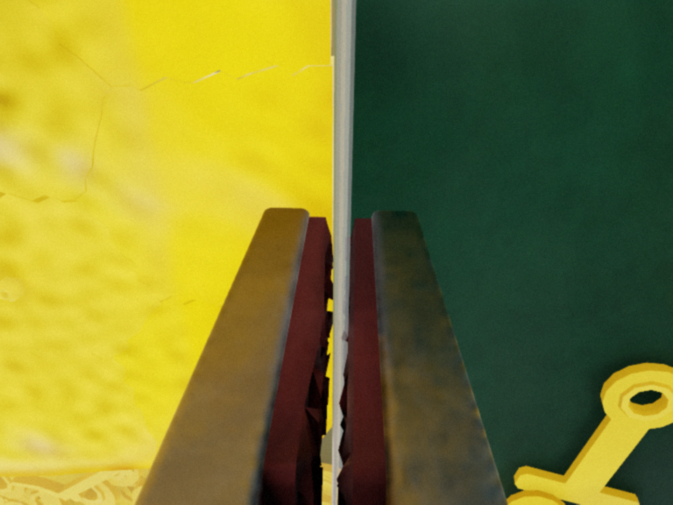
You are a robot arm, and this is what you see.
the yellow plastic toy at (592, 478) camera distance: 16.1 cm
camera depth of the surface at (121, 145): 7.9 cm
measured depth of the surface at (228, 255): 8.6 cm
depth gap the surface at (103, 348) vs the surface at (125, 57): 2.6 cm
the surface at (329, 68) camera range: 6.8 cm
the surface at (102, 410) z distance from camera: 10.5 cm
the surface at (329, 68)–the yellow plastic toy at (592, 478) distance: 14.3 cm
